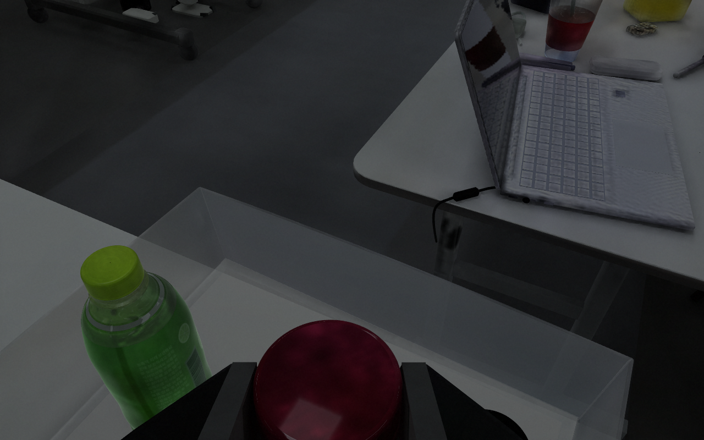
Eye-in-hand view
(1) Quick one: depth of the white rounded bar at (598,65)?
A) 3.225 m
B) 0.945 m
C) 1.746 m
Solution: B
(2) Which is closer to where the photo was taken from, the spot at pixel (628,292) or the laptop at (609,128)?
A) the laptop at (609,128)
B) the spot at pixel (628,292)
Solution: A
(3) Please report the distance between the lens and the spot at pixel (429,247).
A) 3.139 m
B) 1.579 m
Solution: B
(4) The spot at pixel (448,184) — depth?
A) 0.736 m
B) 1.471 m
C) 1.041 m
D) 2.080 m
Solution: A
(5) Compute the depth of the spot at pixel (573,106) in camera coordinates.
A) 0.855 m
B) 0.382 m
C) 0.572 m
Solution: A
(6) How far from the laptop at (609,128) is the white rounded bar at (598,65)?
A) 0.042 m
B) 0.199 m
C) 0.091 m
Solution: B
(7) Which is the more distant of the spot at pixel (665,411) and the spot at pixel (510,270)?
A) the spot at pixel (665,411)
B) the spot at pixel (510,270)
Solution: B
(8) How much distance separates the camera from the spot at pixel (440,126)?
A) 1.218 m
B) 0.841 m
Solution: B
